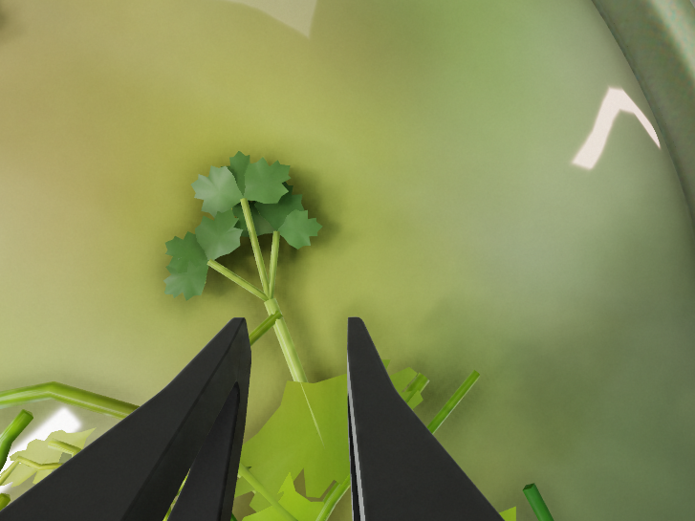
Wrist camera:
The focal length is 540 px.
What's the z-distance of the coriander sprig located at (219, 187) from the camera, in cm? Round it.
16
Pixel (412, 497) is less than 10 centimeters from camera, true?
yes
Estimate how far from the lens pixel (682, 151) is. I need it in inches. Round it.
7
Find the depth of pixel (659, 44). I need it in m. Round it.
0.17
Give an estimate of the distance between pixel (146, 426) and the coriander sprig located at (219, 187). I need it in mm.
93
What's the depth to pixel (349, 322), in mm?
121
